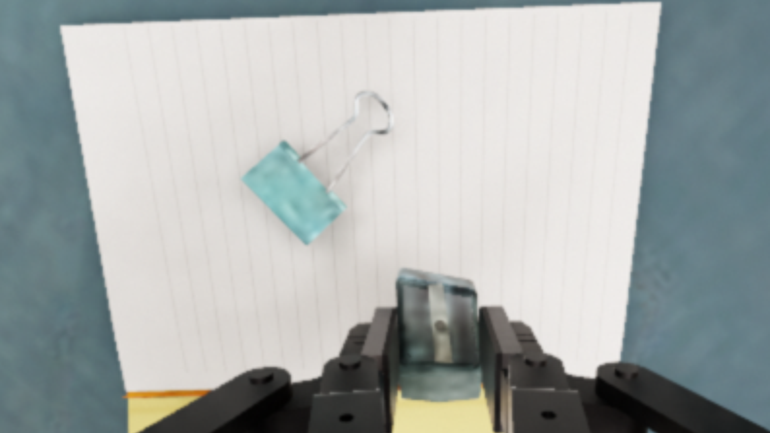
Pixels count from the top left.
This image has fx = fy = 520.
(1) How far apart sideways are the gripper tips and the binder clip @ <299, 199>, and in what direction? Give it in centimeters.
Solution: Should be 4.9cm to the left.
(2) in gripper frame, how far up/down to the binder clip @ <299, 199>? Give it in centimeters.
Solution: It's 3.8cm up in the gripper's frame.
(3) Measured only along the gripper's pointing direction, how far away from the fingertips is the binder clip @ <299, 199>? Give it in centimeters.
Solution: Estimated 4.1cm.
